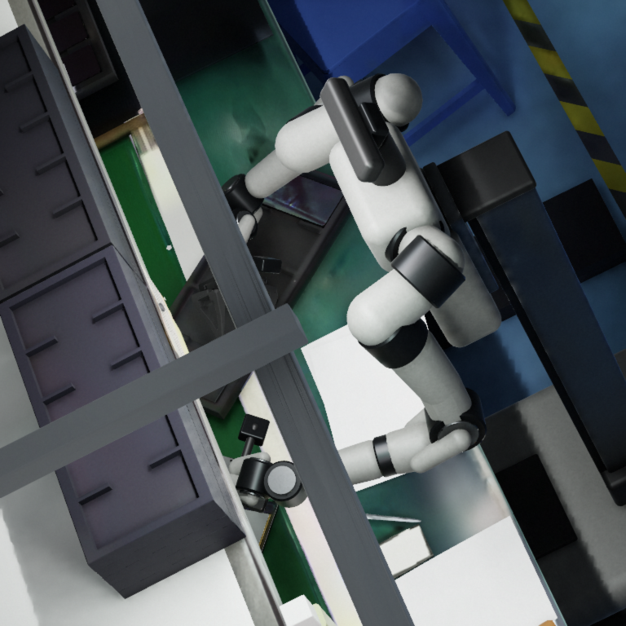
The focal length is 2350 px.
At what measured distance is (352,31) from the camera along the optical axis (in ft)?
15.597

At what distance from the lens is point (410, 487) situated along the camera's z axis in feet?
12.747

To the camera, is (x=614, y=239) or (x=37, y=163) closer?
(x=37, y=163)

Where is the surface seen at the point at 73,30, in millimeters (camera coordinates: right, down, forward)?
(-467, -552, 4583)

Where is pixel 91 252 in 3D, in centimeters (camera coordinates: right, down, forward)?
(-33.9, -9.3, 359.5)

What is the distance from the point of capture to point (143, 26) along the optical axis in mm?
3127

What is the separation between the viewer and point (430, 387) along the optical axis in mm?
3460

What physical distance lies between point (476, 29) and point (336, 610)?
6.013 ft

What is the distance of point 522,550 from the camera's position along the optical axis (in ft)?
12.344

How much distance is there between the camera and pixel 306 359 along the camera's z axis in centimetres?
407.1

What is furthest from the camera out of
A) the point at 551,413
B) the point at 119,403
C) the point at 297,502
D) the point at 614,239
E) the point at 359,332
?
the point at 614,239

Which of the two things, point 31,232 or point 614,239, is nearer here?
point 31,232

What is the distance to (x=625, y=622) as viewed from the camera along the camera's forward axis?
433.1 cm

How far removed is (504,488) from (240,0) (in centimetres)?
106.2

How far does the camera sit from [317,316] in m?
4.108

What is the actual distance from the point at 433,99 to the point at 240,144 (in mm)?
937

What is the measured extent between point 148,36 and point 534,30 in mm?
2195

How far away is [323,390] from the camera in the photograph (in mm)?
4027

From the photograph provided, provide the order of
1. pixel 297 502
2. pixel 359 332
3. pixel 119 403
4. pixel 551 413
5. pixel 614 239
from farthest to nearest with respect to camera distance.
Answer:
1. pixel 614 239
2. pixel 551 413
3. pixel 297 502
4. pixel 359 332
5. pixel 119 403

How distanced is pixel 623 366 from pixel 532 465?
26.1 centimetres

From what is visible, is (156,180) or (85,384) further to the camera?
(156,180)

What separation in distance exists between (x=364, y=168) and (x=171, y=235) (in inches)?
41.75

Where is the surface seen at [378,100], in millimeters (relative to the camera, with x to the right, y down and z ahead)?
(98, -317, 3507)
